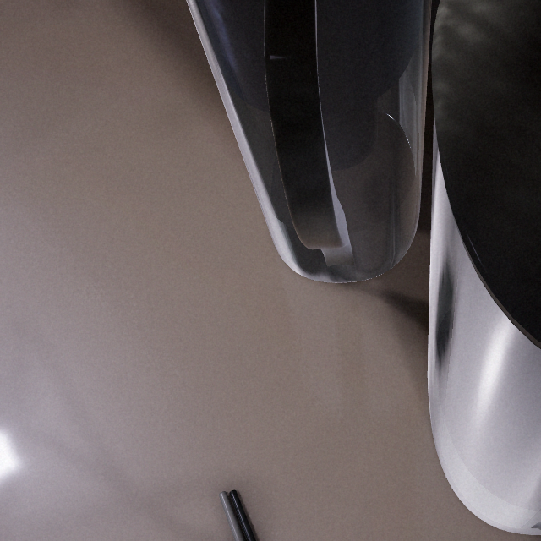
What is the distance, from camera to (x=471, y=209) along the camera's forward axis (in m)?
0.195

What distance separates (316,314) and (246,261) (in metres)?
0.060

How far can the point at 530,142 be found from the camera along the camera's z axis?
19.9cm

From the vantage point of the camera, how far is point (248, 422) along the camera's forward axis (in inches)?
17.32

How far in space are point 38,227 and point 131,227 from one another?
68 millimetres

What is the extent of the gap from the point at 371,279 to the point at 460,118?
10.50 inches

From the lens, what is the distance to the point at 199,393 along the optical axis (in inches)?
17.84

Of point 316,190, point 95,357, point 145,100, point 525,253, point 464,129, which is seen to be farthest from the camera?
point 145,100

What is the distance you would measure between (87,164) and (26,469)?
0.219 m

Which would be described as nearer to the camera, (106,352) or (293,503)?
(293,503)

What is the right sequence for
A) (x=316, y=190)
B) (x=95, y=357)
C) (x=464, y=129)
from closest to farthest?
(x=464, y=129)
(x=316, y=190)
(x=95, y=357)

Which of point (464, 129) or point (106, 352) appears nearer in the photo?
point (464, 129)

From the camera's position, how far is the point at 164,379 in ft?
1.513

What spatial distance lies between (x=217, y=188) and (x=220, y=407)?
0.156m

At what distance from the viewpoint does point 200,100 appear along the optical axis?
0.563 meters

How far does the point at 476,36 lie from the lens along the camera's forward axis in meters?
0.220

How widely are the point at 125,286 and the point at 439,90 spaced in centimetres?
32.1

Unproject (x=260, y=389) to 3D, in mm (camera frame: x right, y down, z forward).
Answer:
(-6, 70, 448)

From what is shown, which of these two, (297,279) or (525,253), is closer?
(525,253)

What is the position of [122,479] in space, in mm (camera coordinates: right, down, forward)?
(-85, 119, 436)

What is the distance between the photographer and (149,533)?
41.9 cm

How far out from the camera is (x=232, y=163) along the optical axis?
20.88 inches

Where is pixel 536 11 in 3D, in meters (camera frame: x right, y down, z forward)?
(0.076, -0.075, 0.220)
